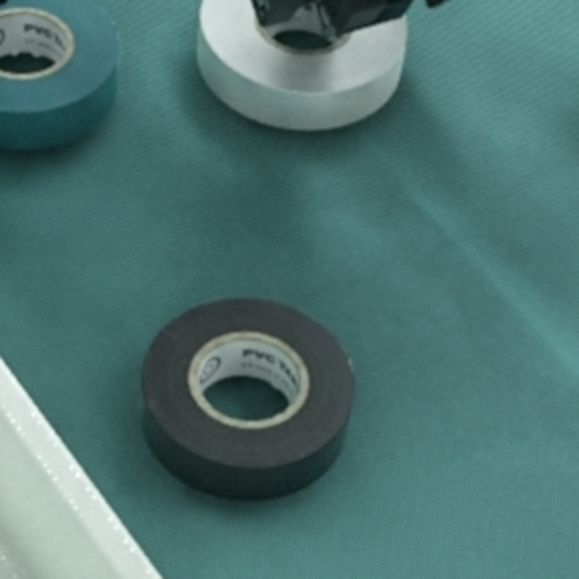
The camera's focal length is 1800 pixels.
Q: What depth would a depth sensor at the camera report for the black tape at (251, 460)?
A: 21.2 inches.
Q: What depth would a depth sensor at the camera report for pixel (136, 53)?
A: 26.7 inches.
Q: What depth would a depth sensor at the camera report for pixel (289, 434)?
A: 21.5 inches.
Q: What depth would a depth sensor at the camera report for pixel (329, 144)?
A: 25.9 inches.
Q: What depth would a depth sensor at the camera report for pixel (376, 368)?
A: 23.3 inches.
